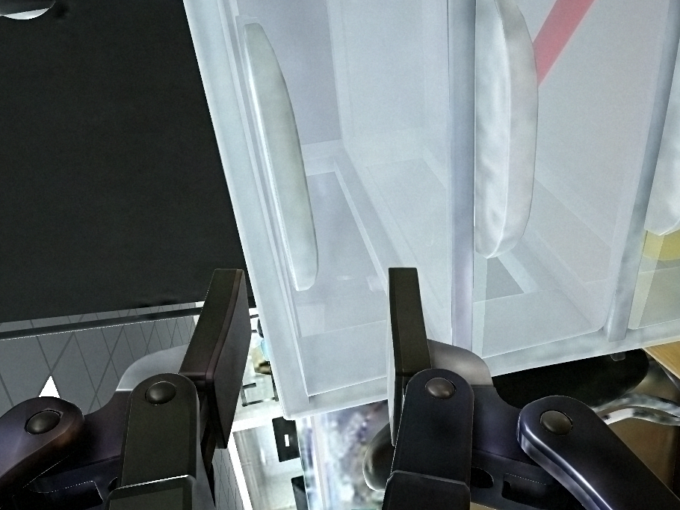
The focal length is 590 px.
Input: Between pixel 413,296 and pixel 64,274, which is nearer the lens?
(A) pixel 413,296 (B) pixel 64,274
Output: A
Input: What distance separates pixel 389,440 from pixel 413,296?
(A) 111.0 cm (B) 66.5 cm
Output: A
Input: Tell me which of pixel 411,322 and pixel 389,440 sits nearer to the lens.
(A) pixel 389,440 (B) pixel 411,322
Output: B
